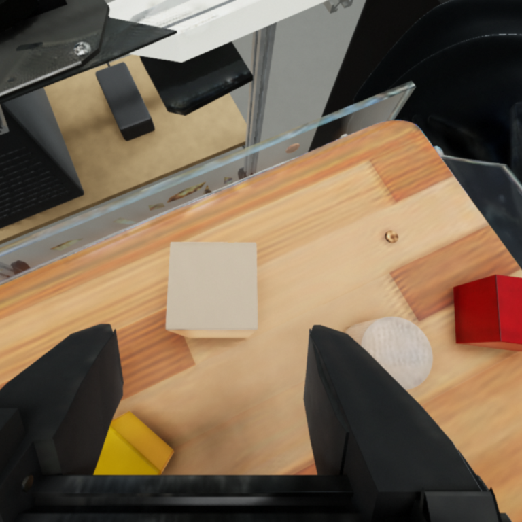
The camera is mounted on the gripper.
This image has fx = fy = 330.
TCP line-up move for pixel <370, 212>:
8.1cm to the right, 2.0cm up
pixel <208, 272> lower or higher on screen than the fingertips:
higher
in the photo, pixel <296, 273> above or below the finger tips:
above
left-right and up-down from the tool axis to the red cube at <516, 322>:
12.4cm to the right, 1.2cm down
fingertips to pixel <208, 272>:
0.2cm to the left, 1.8cm up, 2.2cm forward
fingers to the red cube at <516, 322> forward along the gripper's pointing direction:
4.0cm
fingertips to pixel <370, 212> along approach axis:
10.0cm
